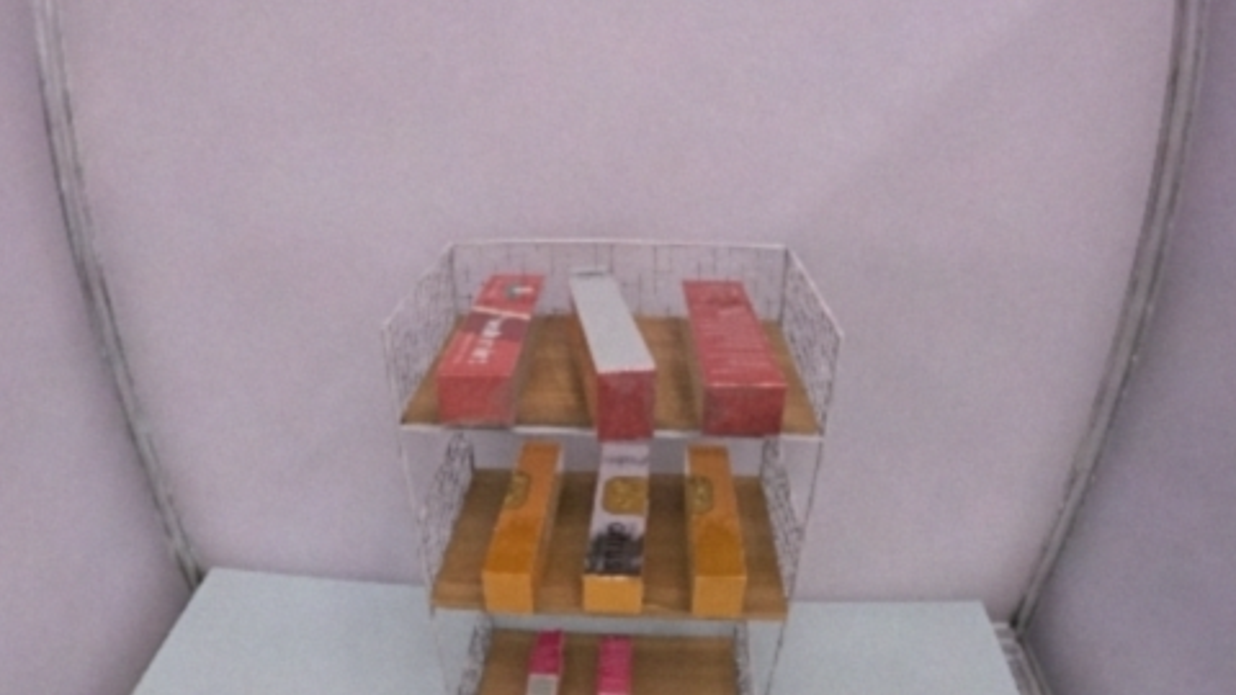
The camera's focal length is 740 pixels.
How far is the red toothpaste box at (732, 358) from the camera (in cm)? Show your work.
Physical span ~ 6.1 cm
Endpoints: (687, 367), (772, 351)
Apparent span = sqrt((772 - 687)**2 + (367 - 351)**2) = 86 px
Distance = focal length * physical span / apparent span = 740 * 6.1 / 86 = 52.5 cm
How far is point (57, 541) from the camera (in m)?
0.713
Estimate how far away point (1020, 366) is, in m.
0.715
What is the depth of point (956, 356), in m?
0.719
